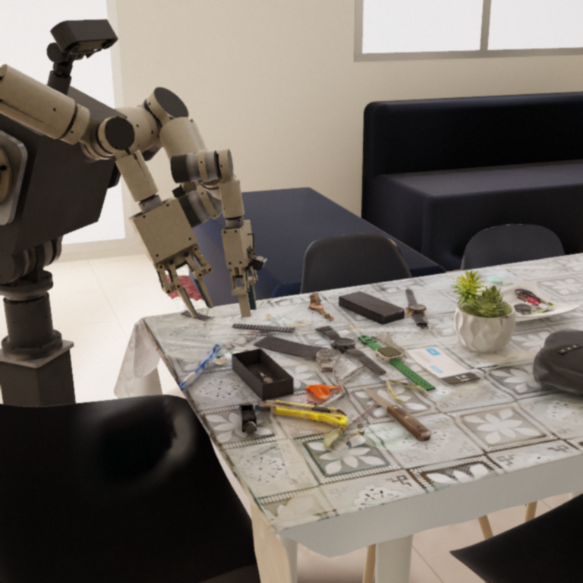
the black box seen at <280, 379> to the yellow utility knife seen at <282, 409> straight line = 13 cm.
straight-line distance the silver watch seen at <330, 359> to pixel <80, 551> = 61 cm.
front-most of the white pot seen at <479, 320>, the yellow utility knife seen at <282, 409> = The yellow utility knife.
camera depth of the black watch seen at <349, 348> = 161 cm.
